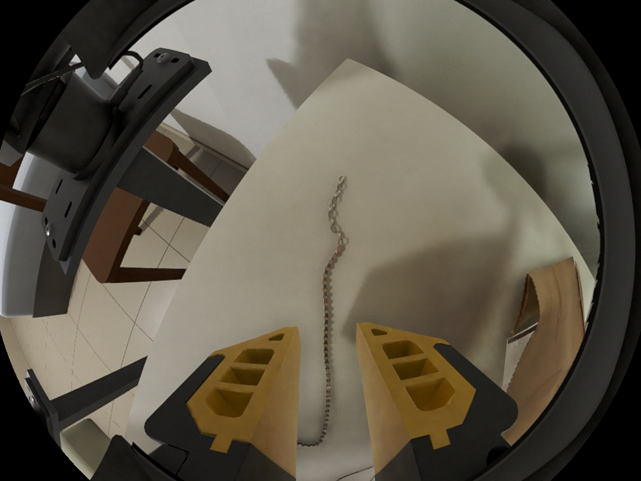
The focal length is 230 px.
**Does the camera see point (246, 7) from a shorter distance than point (138, 416)?**
no

**Taking depth into account, what's the distance between the beaded bracelet @ (325, 344) and point (442, 210)? Reply in plain English.**
I'd say 0.108 m.

**Need depth of the beaded bracelet @ (325, 344) from the camera. Reply in plain English.**
It's 0.117 m away.

